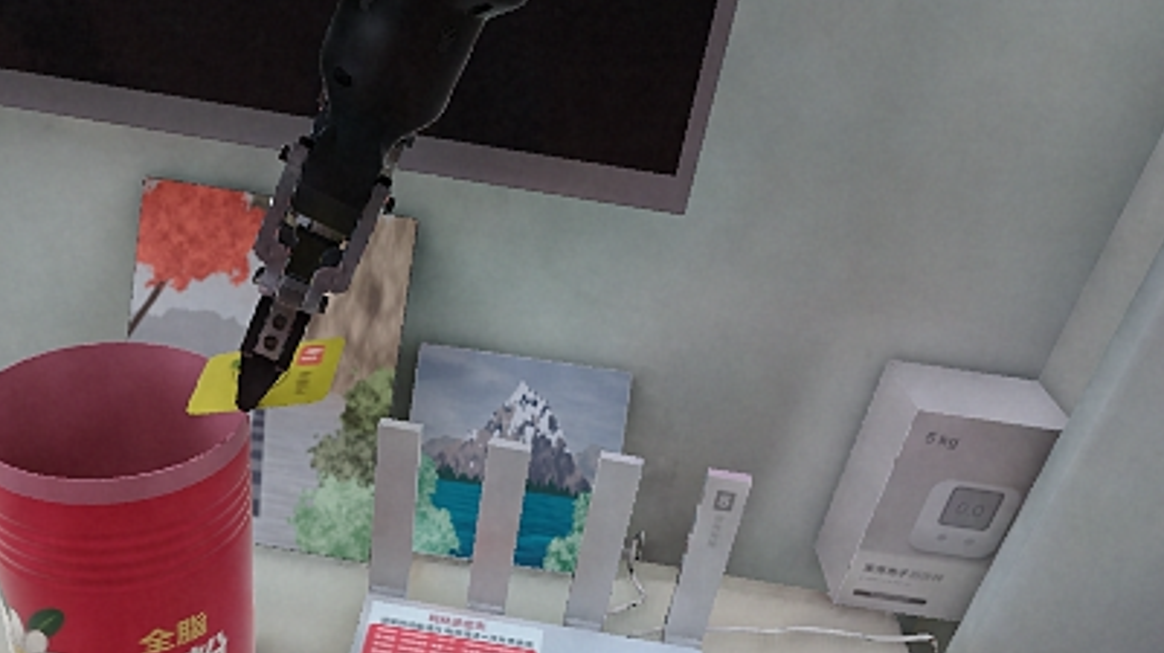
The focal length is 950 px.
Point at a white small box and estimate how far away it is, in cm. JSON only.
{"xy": [910, 480], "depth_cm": 66.3}
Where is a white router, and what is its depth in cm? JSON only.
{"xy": [396, 637], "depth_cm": 60.7}
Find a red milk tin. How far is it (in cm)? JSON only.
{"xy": [149, 483], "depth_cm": 41.7}
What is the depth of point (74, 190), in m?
0.685
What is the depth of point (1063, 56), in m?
0.580
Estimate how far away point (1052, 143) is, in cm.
60.8
